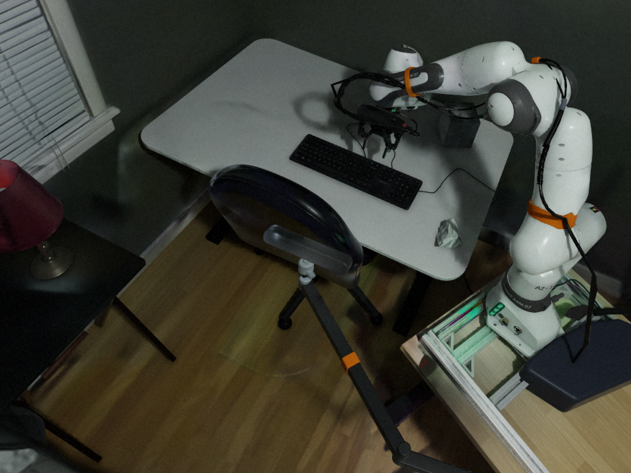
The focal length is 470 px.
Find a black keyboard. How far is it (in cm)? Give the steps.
Location: (351, 174)
Opposite edges: (298, 145), (415, 196)
Span in the image = √((415 − 298)² + (196 − 145)²) = 128 px
Physical span ≈ 45.4 cm
Depth = focal length × physical span / span in the image = 470 × 45.4 / 128 = 166.7 cm
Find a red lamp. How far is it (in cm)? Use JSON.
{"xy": [19, 216], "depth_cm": 110.9}
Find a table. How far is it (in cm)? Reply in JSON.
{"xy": [19, 298], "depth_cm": 127.0}
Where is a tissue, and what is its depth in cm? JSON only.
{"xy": [444, 238], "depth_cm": 144.3}
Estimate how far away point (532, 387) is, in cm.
120.6
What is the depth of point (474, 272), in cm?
230.6
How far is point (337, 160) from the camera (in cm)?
166.3
